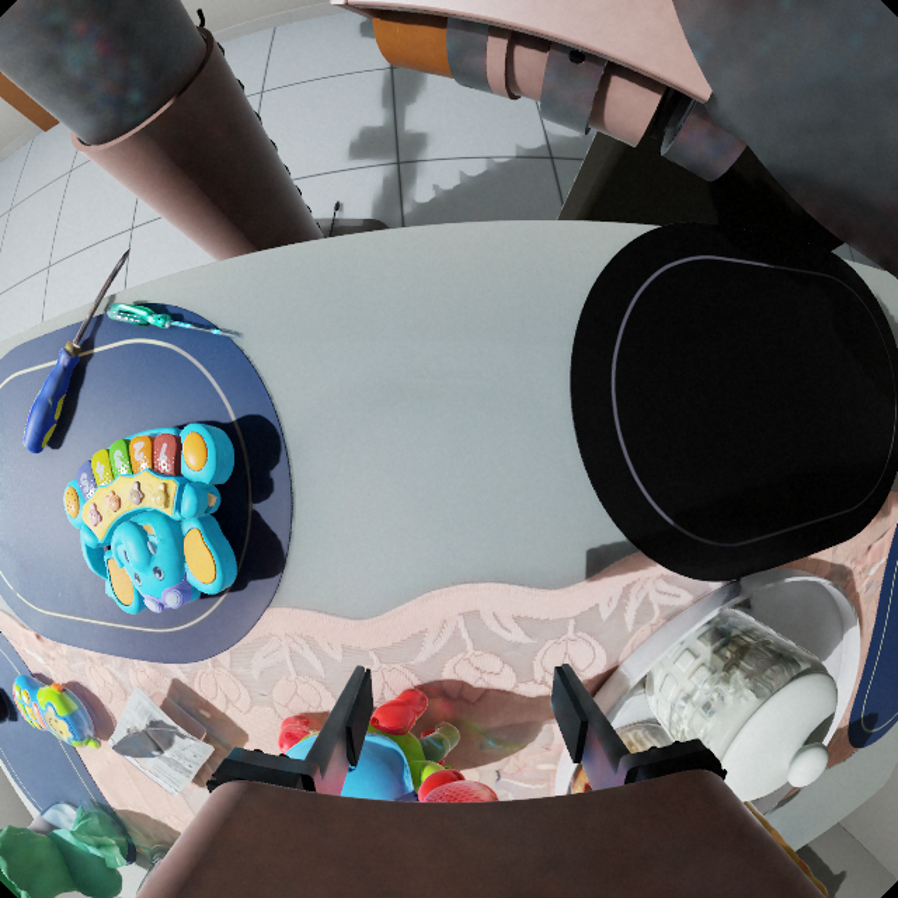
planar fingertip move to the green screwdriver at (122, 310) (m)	left by 0.261 and up by 0.211
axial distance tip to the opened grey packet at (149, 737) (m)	0.080
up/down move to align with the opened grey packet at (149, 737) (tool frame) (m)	down by 0.145
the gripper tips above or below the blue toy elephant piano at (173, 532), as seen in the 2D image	below
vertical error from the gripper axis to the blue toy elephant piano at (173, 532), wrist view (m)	up by 0.048
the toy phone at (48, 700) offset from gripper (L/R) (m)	left by 0.411
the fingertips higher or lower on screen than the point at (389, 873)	higher
